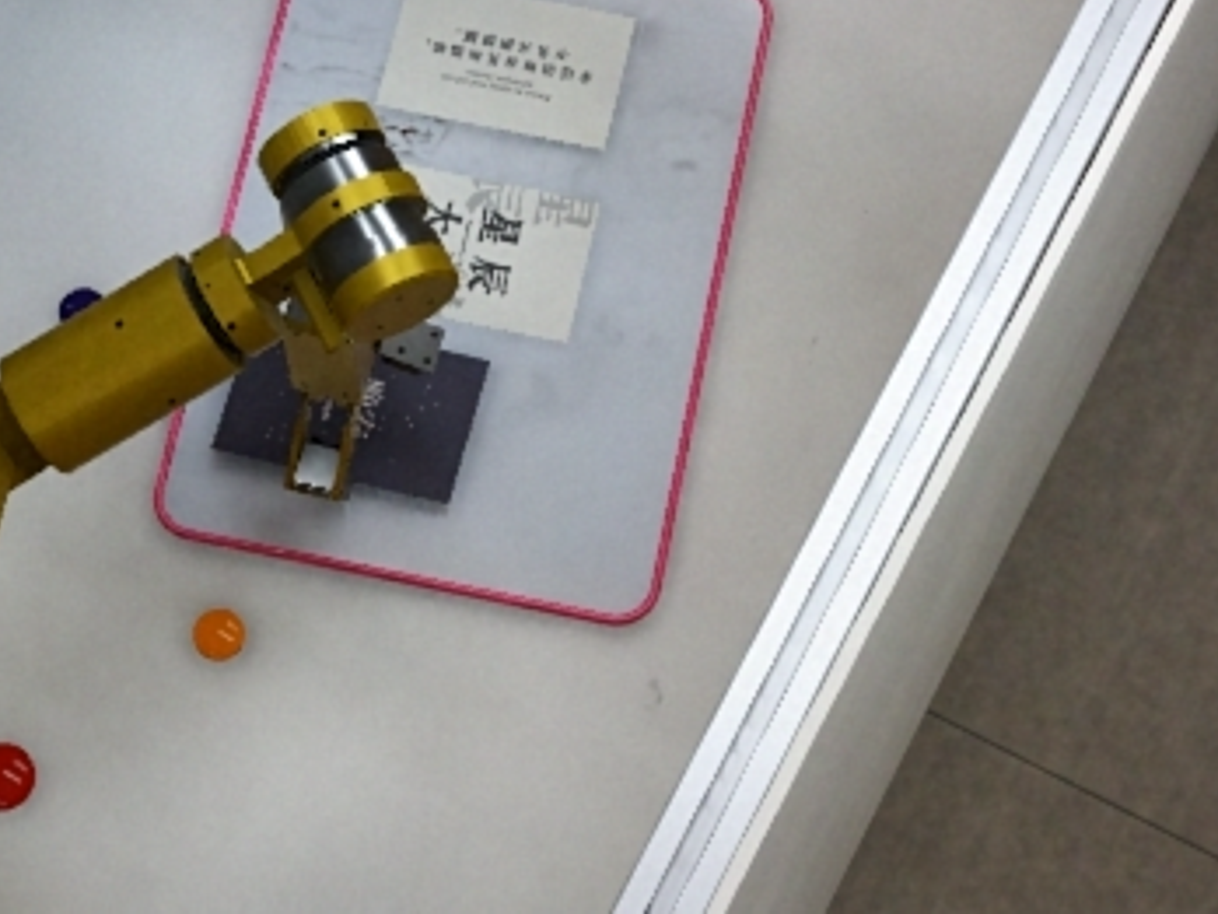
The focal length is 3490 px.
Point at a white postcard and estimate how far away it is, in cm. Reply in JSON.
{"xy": [456, 26], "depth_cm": 215.8}
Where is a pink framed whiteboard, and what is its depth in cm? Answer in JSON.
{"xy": [589, 481], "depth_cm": 203.7}
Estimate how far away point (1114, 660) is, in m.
2.75
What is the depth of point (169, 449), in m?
2.06
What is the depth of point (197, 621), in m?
2.01
